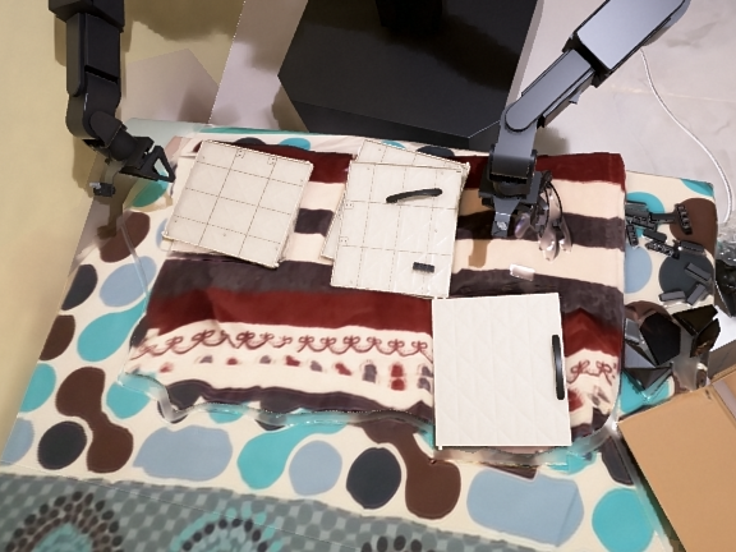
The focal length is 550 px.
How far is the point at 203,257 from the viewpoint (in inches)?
48.52

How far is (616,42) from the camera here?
31.01 inches

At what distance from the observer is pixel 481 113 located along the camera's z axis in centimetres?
132.5

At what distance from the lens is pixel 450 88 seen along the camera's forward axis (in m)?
1.358

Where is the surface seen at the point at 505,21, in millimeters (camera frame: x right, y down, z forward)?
(350, -648, 1377)

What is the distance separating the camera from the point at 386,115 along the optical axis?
1.374m

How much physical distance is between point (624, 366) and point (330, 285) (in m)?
0.589

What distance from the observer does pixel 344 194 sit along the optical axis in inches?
47.00

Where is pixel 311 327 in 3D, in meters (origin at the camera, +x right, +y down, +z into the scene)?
(-0.115, 0.106, 1.124)

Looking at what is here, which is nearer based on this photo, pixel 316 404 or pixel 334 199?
pixel 316 404

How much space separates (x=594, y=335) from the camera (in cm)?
99.1

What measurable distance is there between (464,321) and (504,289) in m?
0.102

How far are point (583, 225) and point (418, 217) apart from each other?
0.331 metres

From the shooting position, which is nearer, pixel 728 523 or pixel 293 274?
pixel 728 523

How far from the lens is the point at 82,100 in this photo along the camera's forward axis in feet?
3.227

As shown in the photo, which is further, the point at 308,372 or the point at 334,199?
the point at 334,199

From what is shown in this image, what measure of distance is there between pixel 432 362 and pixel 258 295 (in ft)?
1.291
